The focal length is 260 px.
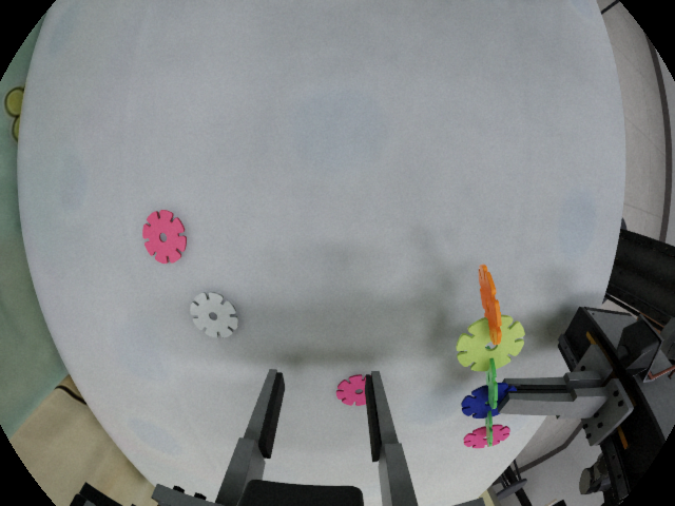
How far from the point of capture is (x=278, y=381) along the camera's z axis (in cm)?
11.5

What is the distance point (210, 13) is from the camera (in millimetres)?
95

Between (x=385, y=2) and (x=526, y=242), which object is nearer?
(x=385, y=2)

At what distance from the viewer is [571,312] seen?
17.2 centimetres

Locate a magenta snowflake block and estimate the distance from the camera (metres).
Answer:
(360, 384), 0.166 metres

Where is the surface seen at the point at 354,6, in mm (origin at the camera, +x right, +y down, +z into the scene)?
(10, -141, 102)

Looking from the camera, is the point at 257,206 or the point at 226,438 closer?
the point at 257,206

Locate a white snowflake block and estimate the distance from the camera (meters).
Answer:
(210, 306), 0.143 meters

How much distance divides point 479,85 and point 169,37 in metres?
0.19

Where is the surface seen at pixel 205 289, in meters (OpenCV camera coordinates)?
(-0.080, 0.022, 0.143)

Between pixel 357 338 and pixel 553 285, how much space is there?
0.17m

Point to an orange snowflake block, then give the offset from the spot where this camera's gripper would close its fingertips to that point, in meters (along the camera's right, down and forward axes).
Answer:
(495, 306), offset (0.060, -0.049, -0.048)

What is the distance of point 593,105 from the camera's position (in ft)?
0.39

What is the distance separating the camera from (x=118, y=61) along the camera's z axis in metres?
0.10

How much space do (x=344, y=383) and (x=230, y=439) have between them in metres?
0.14

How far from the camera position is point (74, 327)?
0.478 feet

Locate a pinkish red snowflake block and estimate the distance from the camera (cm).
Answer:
(151,246), 13.0 cm

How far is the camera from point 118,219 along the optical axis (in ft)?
0.41

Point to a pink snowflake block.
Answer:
(478, 436)

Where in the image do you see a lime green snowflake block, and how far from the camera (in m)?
[469, 356], 0.100 m

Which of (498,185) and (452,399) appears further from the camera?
(452,399)

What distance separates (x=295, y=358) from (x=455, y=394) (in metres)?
0.14

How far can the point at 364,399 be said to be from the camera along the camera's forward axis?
0.561 ft
